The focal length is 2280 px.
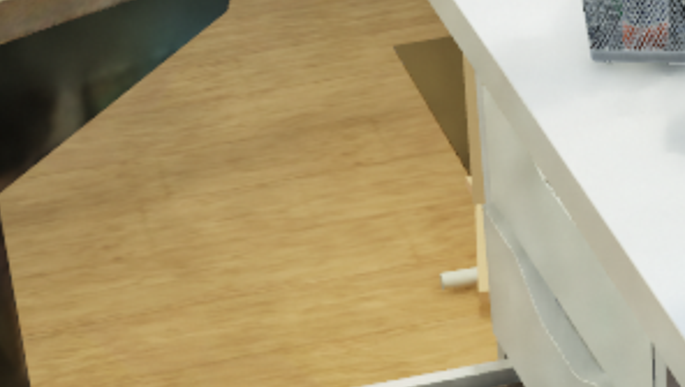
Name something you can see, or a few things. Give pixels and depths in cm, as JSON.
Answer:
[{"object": "mesh bin", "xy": [609, 35], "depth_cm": 139.1}]

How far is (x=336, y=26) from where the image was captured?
3.329m

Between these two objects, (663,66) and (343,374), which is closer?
(663,66)

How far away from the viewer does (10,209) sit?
2903mm

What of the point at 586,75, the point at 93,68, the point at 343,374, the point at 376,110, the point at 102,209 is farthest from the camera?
the point at 376,110

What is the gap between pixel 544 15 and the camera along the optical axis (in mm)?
1434

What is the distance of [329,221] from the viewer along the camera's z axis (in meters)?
2.793

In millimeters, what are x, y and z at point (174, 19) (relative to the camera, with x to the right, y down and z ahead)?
(-113, -117, 1539)

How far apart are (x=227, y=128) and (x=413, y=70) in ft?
0.919

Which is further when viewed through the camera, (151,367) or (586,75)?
(151,367)

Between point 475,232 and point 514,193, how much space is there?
1.255 metres

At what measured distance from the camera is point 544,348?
1.449m

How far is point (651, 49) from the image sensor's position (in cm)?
135.6

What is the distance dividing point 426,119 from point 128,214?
43.2cm

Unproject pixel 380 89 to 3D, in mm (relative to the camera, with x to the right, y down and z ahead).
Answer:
(52, -142, 3122)

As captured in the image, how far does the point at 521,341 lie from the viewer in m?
1.510

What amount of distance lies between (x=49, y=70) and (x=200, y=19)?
0.117 metres

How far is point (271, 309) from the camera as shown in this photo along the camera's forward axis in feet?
8.575
